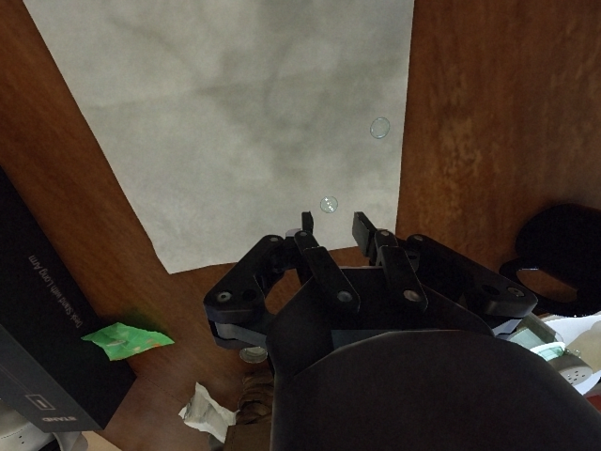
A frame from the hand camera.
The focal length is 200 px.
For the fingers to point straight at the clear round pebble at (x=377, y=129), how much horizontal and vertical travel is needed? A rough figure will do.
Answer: Right 4 centimetres and up 7 centimetres.
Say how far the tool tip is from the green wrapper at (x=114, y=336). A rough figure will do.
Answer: 33 centimetres.
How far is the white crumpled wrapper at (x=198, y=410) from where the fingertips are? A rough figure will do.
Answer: 41 centimetres.
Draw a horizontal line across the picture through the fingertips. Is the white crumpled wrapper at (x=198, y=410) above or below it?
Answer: Below.
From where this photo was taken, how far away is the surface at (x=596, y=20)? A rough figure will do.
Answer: 16 centimetres.
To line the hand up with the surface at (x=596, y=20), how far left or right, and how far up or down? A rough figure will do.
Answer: Right 21 centimetres and up 15 centimetres.
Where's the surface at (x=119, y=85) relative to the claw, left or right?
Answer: Left.
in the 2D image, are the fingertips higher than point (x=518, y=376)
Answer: Yes.
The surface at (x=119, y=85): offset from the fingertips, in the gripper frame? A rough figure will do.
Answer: Left 17 centimetres, up 10 centimetres and forward 5 centimetres.
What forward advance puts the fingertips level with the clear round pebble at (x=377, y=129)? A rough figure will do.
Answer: 4 centimetres.
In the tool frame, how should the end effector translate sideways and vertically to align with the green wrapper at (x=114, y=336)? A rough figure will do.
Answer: Left 27 centimetres and down 18 centimetres.
